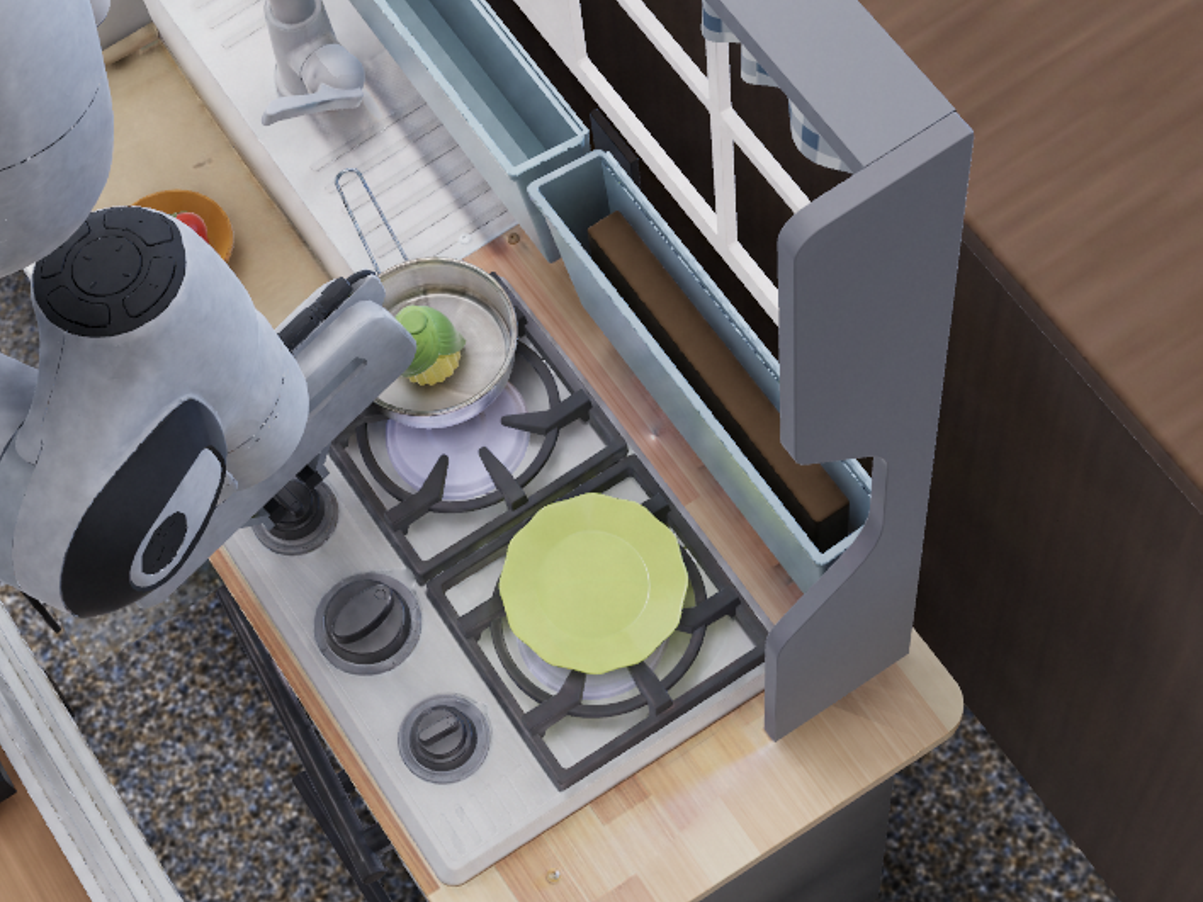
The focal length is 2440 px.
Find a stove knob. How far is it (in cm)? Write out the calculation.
Position in the image: (379, 610)
Opposite edges: (322, 621), (410, 621)
Apparent size = 410 - 322 = 88 px
True size ≈ 4.8 cm
Depth = focal length × true size / apparent size = 2440 × 4.8 / 88 = 133.1 cm
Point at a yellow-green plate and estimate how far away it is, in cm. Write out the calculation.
Position in the image: (593, 614)
Opposite edges: (530, 647), (658, 519)
Apparent size = √((658 - 530)² + (647 - 519)²) = 181 px
True size ≈ 9.7 cm
Depth = focal length × true size / apparent size = 2440 × 9.7 / 181 = 130.8 cm
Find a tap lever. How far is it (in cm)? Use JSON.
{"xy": [323, 77], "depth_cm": 141.6}
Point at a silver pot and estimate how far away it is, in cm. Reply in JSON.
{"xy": [454, 286], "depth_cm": 137.4}
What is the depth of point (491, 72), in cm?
133.9
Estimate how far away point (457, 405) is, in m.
1.318
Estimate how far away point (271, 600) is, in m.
1.347
